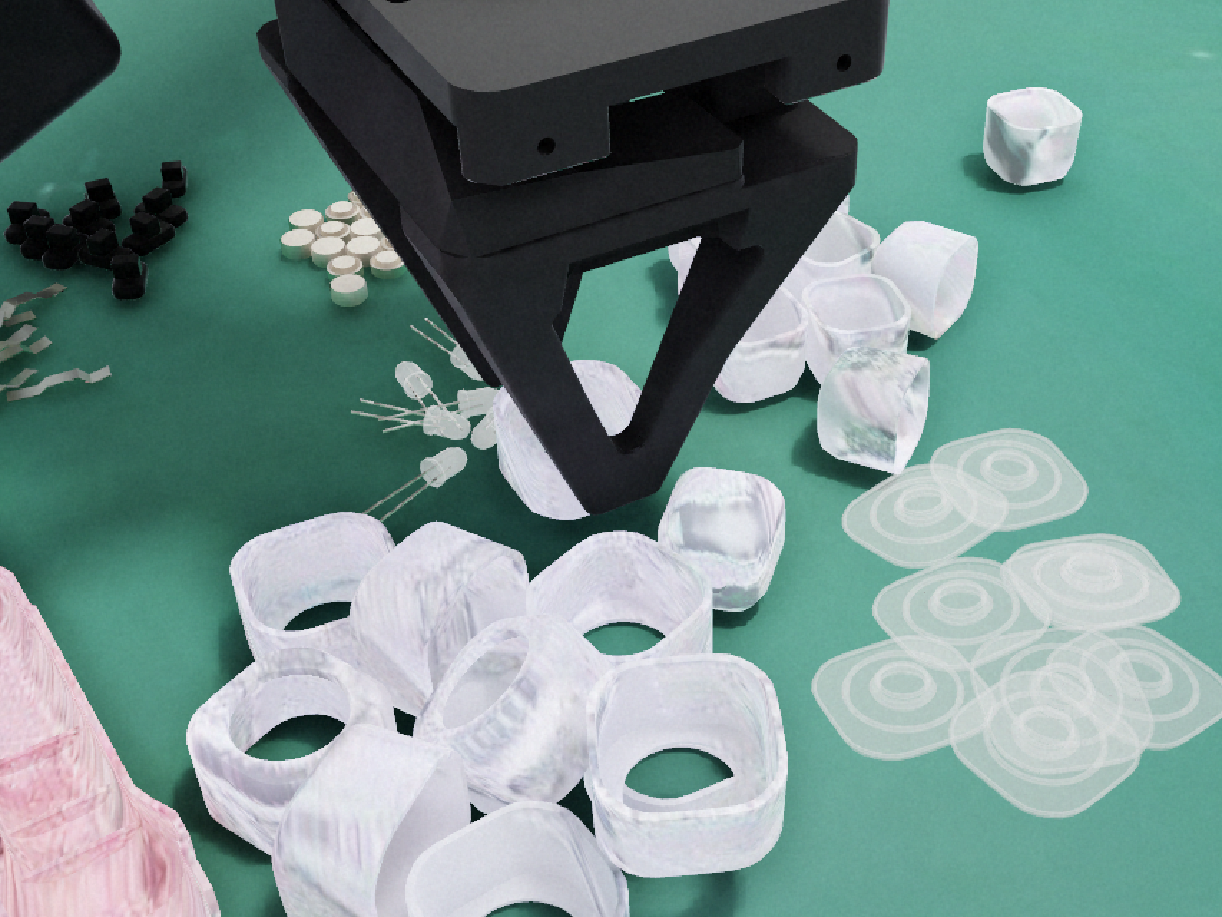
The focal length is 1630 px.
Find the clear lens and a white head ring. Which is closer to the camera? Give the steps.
Clear lens: pixel (951, 507), depth ≈ 29.0 cm
White head ring: pixel (489, 863), depth ≈ 23.1 cm
Comparison: 23.1 < 29.0
Answer: white head ring
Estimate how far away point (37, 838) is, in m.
0.24
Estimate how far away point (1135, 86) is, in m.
0.43
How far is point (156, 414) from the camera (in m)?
0.32
